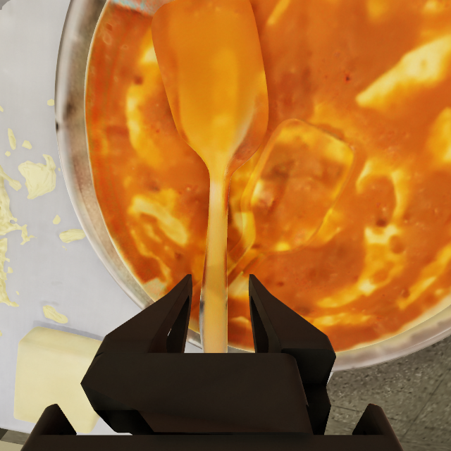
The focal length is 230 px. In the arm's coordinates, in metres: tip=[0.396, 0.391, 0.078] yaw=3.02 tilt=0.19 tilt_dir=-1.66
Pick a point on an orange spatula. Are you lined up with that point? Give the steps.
Orange spatula: pixel (223, 112)
Going straight down, the gripper lands at: (220, 273)
Gap right in the image ≈ 0.003 m
Gap up in the image ≈ 0.110 m
Image right, in the arm's axes = (cos(yaw), sin(yaw)) = (cos(3.02), sin(3.02)) = (-0.993, 0.121)
Image up, in the arm's axes = (-sin(yaw), cos(yaw)) = (-0.121, -0.993)
Move = gap right × image right + gap up × image up = 0.003 × (-0.993, 0.121) + 0.110 × (-0.121, -0.993) = (-0.016, -0.109) m
Target = tip + move = (0.396, 0.391) + (-0.016, -0.109) = (0.380, 0.282) m
Length of the move = √((-0.016)² + (-0.109)²) = 0.110 m
Lined up (within 0.02 m)? 0.110 ≥ 0.02, so no
